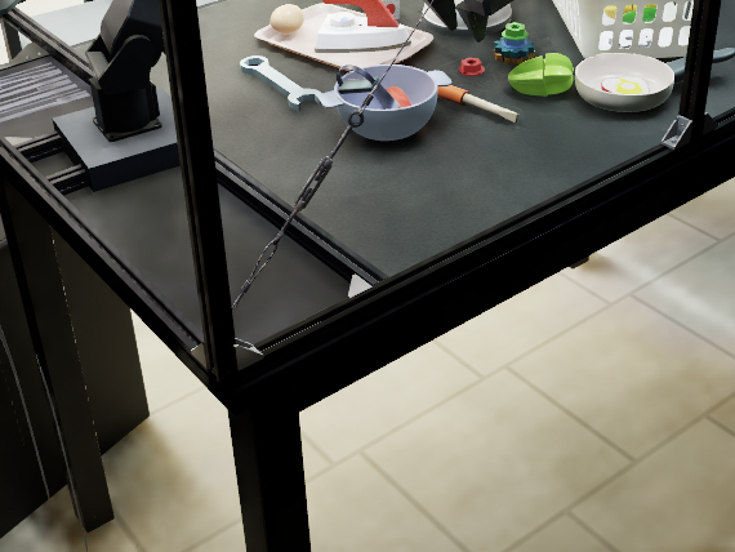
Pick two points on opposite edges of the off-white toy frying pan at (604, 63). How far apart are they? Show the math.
Physical size ≈ 11.9 cm
Edges: (575, 82), (676, 82)
Apparent size = 676 - 575 = 101 px
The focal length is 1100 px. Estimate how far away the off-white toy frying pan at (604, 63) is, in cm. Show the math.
Depth = focal length × physical size / apparent size = 1100 × 11.9 / 101 = 129.6 cm
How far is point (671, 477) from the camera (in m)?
1.805
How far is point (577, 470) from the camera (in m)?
1.831
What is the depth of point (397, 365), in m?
2.079
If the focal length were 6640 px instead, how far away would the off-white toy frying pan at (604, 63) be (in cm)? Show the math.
Depth = focal length × physical size / apparent size = 6640 × 11.9 / 101 = 782.3 cm
